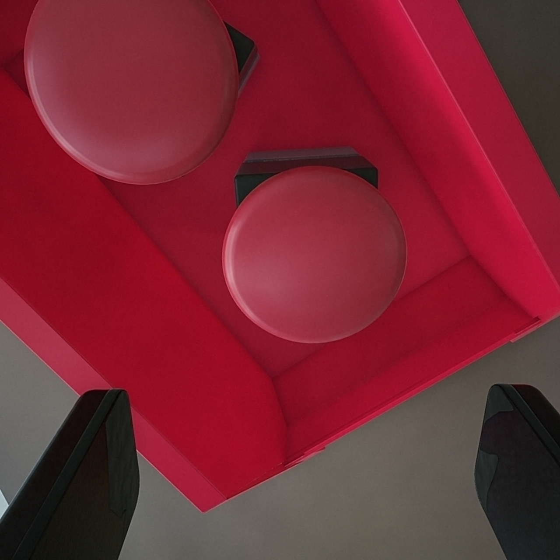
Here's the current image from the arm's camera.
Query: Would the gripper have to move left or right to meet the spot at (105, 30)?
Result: left
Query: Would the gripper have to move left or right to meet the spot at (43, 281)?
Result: left
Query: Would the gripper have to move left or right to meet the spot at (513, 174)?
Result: right
